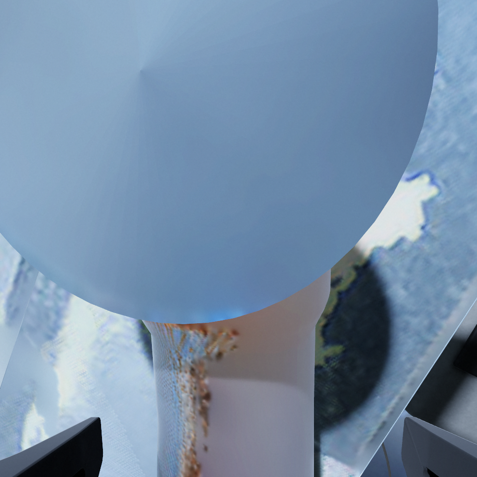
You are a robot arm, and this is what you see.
<question>What is the separation between the fingertips and point <267, 334>?</question>
<answer>1.2 inches</answer>
<question>How far apart sideways are the gripper tips and point <3, 242>, and in what direction?</question>
<answer>5.2 inches left</answer>
<question>Going 9 inches along the direction the fingers point: short of point <3, 242> still?</question>
<answer>No</answer>
<question>Left or right of the claw is point <318, 378>?</question>
<answer>Right</answer>
<question>Identify whether the end effector should move up or down in the wrist image to point at point <3, 242>.</question>
<answer>Up</answer>
